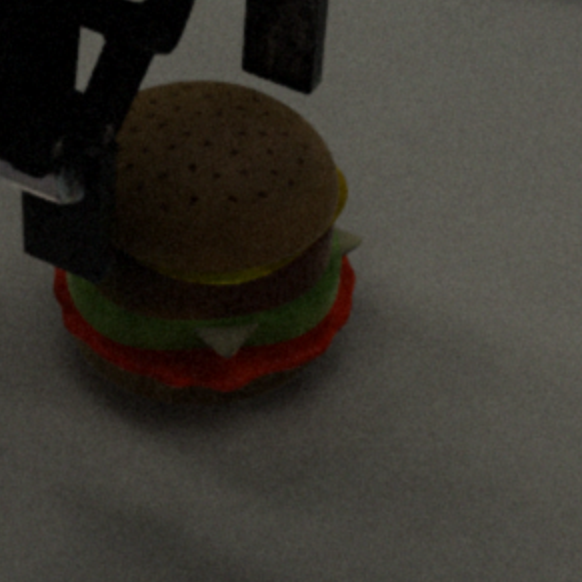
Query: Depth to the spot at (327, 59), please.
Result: About 22.4 in.
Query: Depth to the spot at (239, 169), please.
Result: About 16.6 in.
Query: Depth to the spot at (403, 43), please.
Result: About 22.8 in.
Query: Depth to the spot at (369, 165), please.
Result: About 20.7 in.
